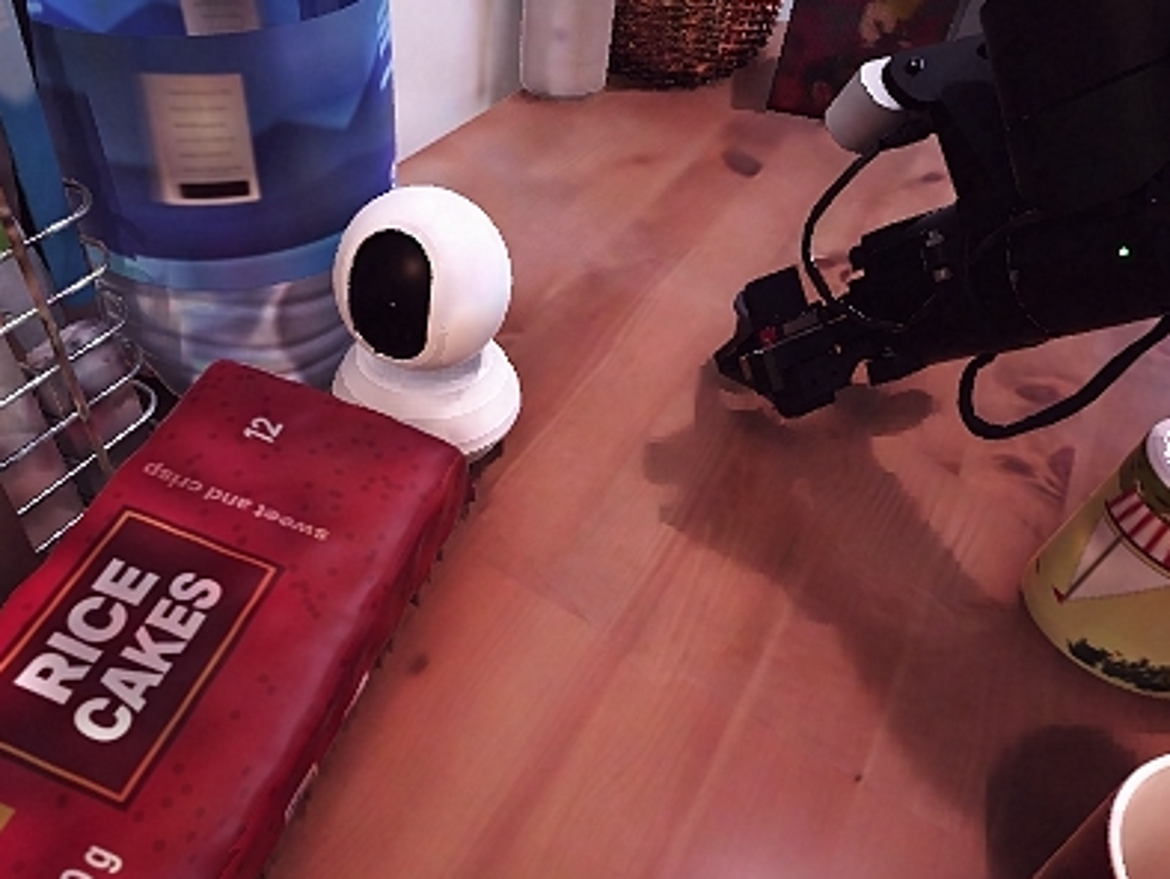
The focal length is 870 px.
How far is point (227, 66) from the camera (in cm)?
30.7
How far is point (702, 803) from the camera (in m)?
0.300
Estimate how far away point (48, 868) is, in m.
0.243
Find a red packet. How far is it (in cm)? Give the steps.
Position in the image: (256, 562)
Opposite edges: (12, 594), (320, 767)
Size in the image = sqrt((320 - 12)**2 + (767 - 594)**2) = 353 px
True size ~ 12.1 cm
Distance from the camera = focal length * true size / size in the image = 870 * 12.1 / 353 = 29.8 cm
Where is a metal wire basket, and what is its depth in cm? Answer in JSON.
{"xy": [63, 366], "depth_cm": 31.9}
